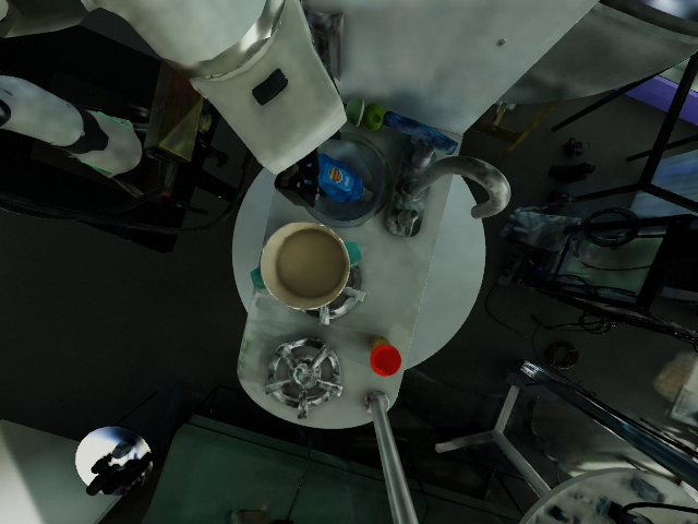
the point at column 394, row 154 range from camera: 37.2 centimeters
real distance the point at column 394, row 154 to the point at column 510, row 61: 17.3 centimeters
the green toy vegetable at column 370, row 114 z distance from camera: 33.3 centimeters
greater camera distance (the cream pot at column 299, row 262, the point at column 418, row 513): the point at column 418, row 513
camera range to the point at column 402, row 242: 38.1 centimeters
the point at column 368, row 127 or the point at column 169, row 133 in front: the point at column 169, row 133
